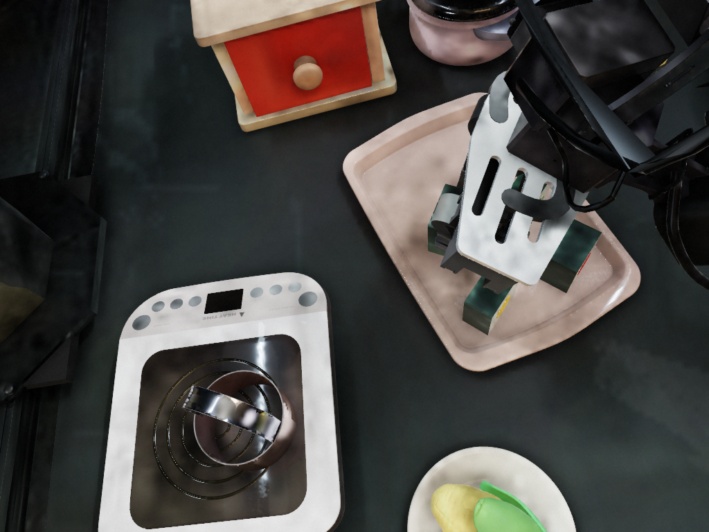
the spot at (388, 520) depth value (cm) = 34.7
the spot at (25, 81) to the spot at (79, 1) straight line (cm) = 10.9
the spot at (79, 1) depth (cm) = 60.7
distance from camera to the spot at (104, 287) (cm) = 45.4
viewer distance to the spot at (190, 326) (cm) = 39.1
camera-nearest of the spot at (148, 456) and the spot at (25, 81) = spot at (148, 456)
